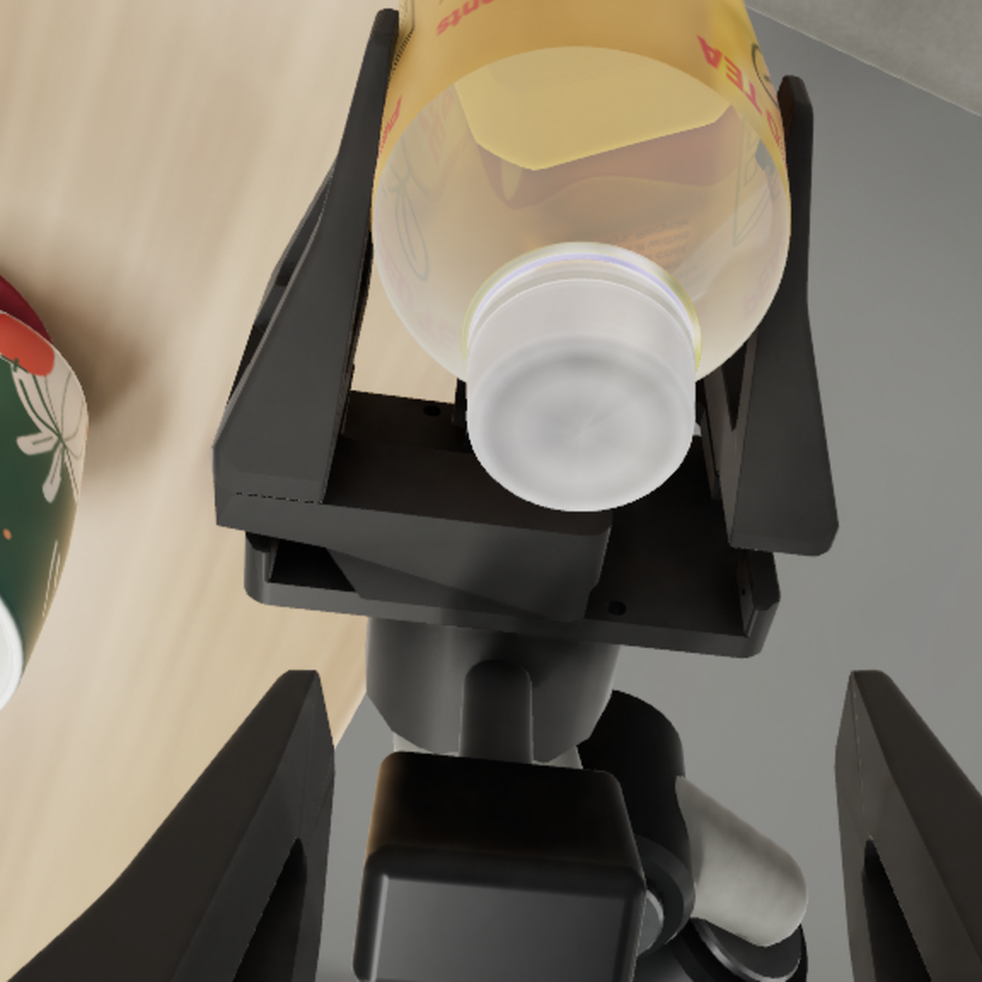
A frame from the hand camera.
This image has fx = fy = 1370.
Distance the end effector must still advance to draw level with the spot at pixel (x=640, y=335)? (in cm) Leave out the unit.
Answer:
5.2
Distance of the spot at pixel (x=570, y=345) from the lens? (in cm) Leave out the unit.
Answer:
16.2
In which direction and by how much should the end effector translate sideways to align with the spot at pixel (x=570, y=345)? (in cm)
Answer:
left 0.2
